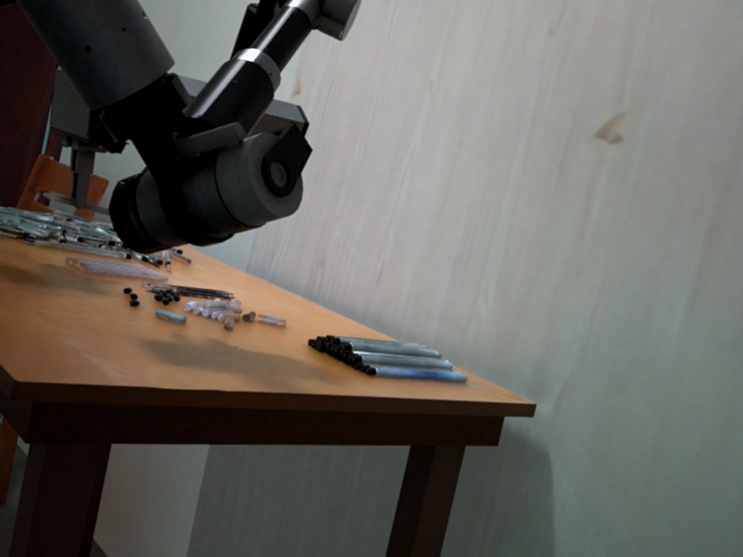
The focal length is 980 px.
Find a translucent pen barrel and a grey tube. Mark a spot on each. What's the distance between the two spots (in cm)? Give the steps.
Translucent pen barrel: pixel (103, 270), depth ≈ 138.3 cm
Grey tube: pixel (417, 363), depth ≈ 118.3 cm
Offset in the image plane ≈ 46.3 cm
Depth offset = 138.3 − 118.3 = 20.0 cm
Distance = √(offset in the image plane² + depth offset²) = √(46.3² + 20.0²) = 50.4 cm
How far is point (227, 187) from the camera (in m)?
0.657
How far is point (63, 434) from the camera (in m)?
0.854
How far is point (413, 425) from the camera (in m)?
1.097
